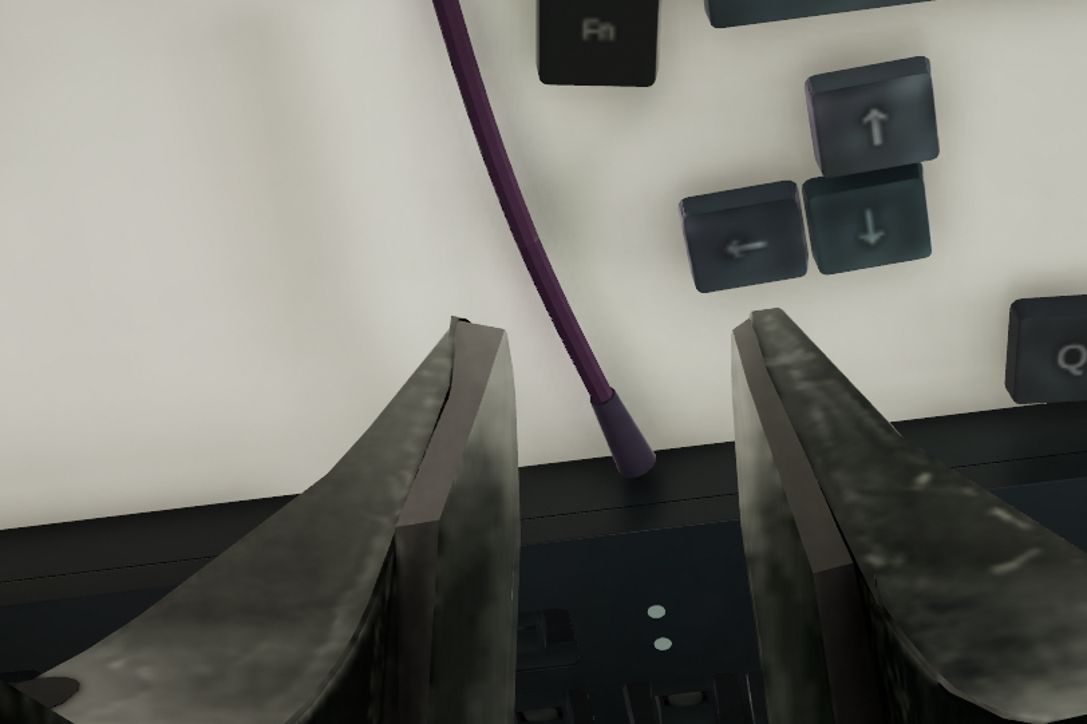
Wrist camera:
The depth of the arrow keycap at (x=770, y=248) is 22.3 cm.
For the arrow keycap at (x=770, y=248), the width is 1.6 cm.
